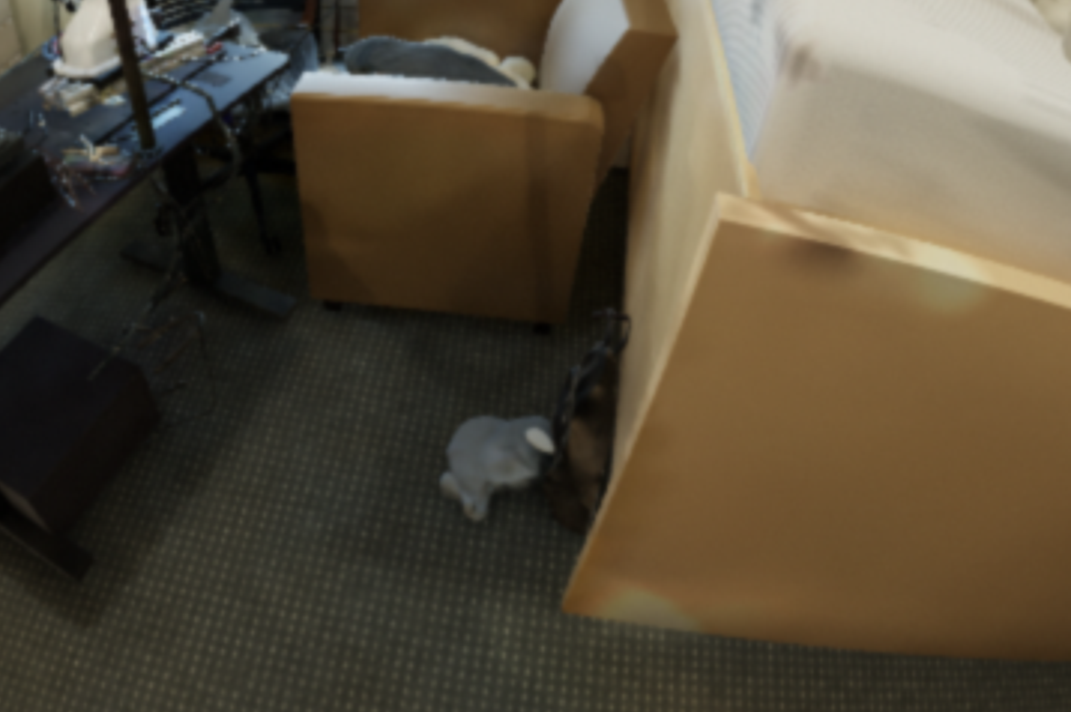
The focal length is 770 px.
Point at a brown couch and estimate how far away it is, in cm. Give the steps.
Position in the image: (492, 160)
Endpoints: (290, 104), (621, 142)
Size in pixels = √((621 − 290)² + (142 − 104)²) = 333 px
Actual size ≈ 68.6 cm
Depth = focal length × actual size ÷ size in pixels = 770 × 68.6 ÷ 333 = 158.6 cm
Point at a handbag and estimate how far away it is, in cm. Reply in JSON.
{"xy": [578, 483], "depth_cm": 147.7}
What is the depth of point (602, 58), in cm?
142.3
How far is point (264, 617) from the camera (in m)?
1.37
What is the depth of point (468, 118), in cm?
143.2
